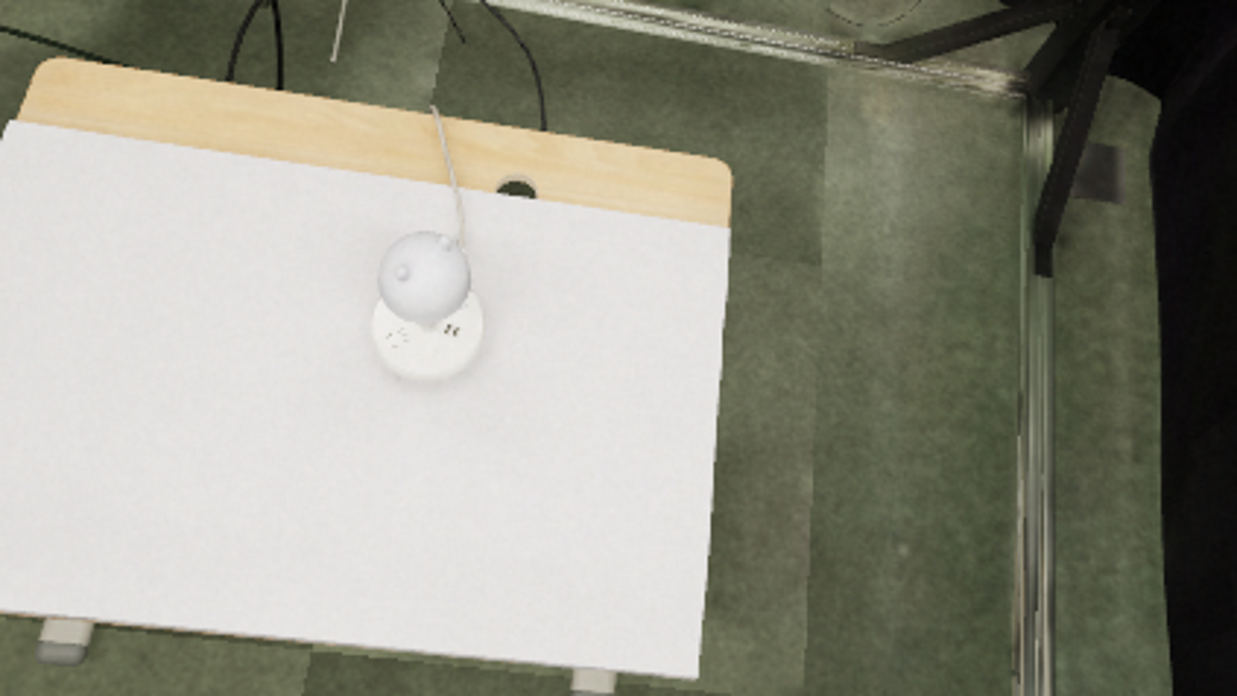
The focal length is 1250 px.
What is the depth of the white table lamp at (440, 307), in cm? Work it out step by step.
Real span: about 11.2 cm
Opposite edges: (374, 307), (482, 307)
Apparent span = 482 - 374 = 108 px
Distance = focal length * real span / apparent span = 1250 * 11.2 / 108 = 129.6 cm
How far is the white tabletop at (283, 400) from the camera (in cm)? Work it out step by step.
Real span: about 50.2 cm
Opposite edges: (261, 636), (307, 163)
Apparent span = sqrt((307 - 261)^2 + (636 - 163)^2) = 475 px
Distance = focal length * real span / apparent span = 1250 * 50.2 / 475 = 132.1 cm
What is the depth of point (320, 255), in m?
1.36
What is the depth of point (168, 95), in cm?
143.8
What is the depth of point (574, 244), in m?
1.43
